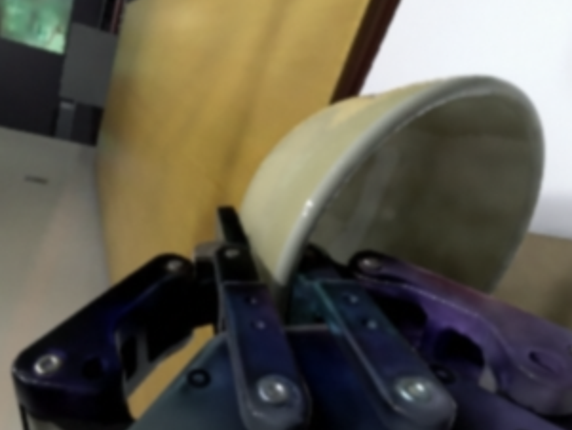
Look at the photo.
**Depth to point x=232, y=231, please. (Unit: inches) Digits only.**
5.8

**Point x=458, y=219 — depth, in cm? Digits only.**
21.7

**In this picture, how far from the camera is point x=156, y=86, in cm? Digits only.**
107.5

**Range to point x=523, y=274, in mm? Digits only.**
254

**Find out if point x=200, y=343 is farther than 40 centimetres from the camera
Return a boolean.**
True

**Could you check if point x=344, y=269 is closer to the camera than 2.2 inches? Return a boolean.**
False

